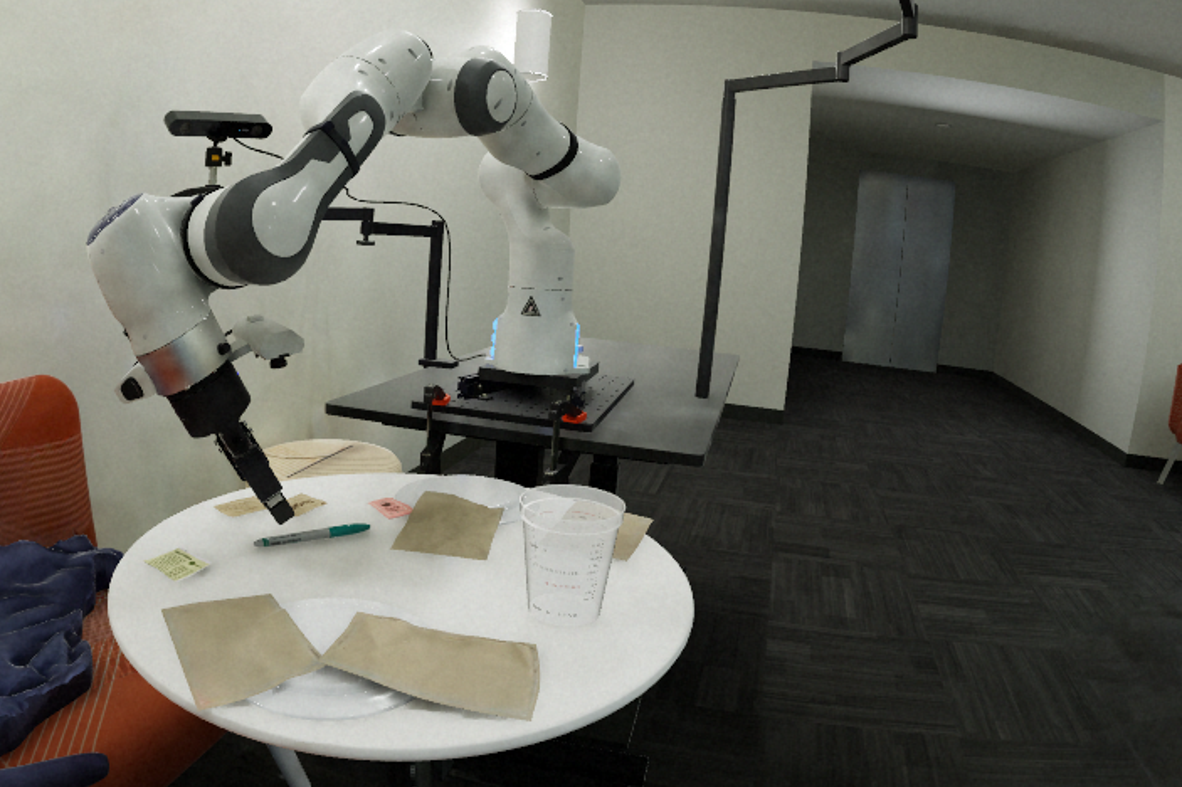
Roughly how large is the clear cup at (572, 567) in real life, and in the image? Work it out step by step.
Real size ≈ 13.5 cm
Edge pixels: (572, 484), (572, 626)
Size in the image = 626 − 484 = 142 px
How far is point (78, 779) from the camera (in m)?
0.62
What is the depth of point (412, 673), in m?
0.53
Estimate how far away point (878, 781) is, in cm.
136.1
